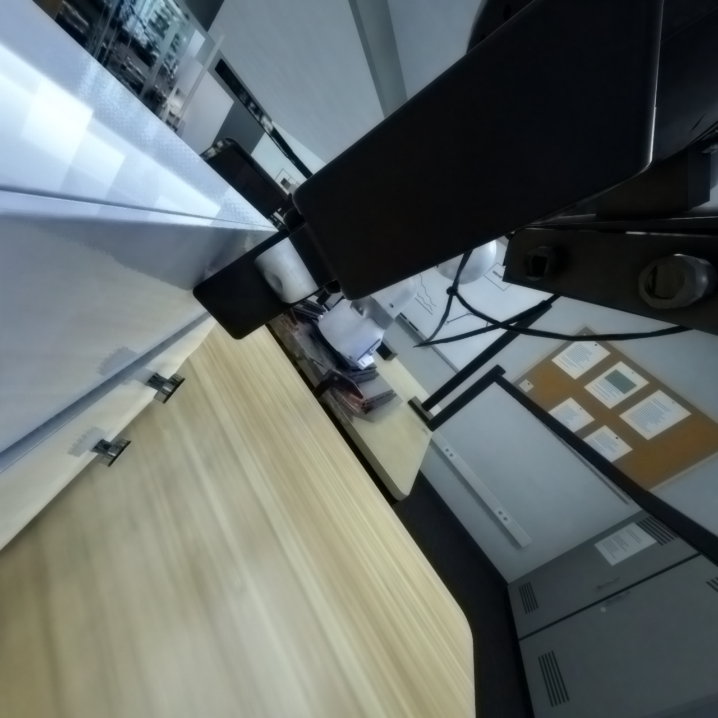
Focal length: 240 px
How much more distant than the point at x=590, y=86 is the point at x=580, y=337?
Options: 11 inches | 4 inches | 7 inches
4 inches
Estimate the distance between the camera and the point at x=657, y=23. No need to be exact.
1 inch
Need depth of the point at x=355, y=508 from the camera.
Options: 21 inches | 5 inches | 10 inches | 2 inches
10 inches
